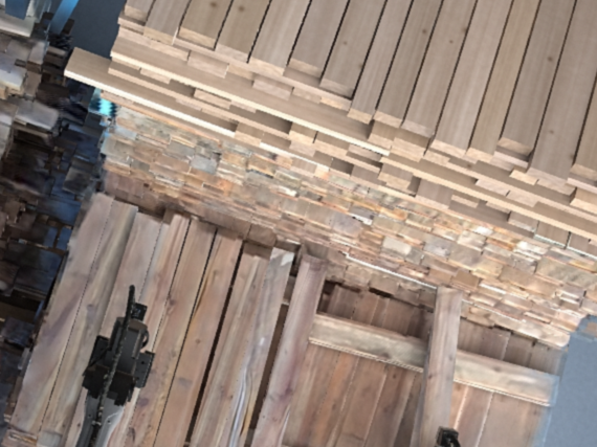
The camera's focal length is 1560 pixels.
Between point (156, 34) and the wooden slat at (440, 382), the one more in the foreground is point (156, 34).
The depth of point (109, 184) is 3.19 m.
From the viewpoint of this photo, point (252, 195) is 3.03 m away.
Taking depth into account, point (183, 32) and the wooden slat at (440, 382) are 0.90 m apart.
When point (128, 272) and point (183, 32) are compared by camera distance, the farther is point (128, 272).
